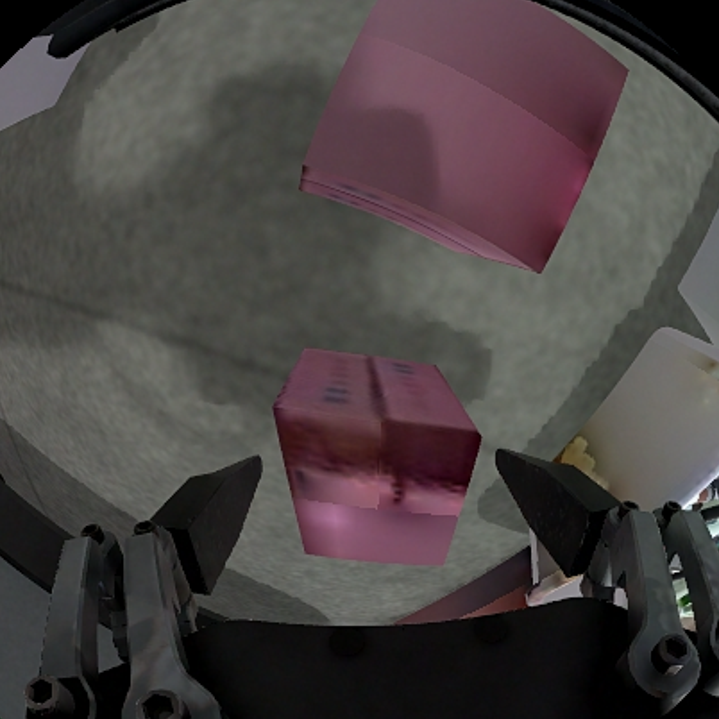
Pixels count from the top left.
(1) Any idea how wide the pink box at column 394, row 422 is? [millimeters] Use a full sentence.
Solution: Side to side, the width of the pink box at column 394, row 422 is about 61 mm.
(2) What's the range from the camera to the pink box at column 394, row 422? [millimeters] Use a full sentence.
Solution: The estimated depth of the pink box at column 394, row 422 from the camera is 94 mm.
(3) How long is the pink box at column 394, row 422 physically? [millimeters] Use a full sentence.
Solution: Lengthwise, the pink box at column 394, row 422 comes in at around 87 mm.
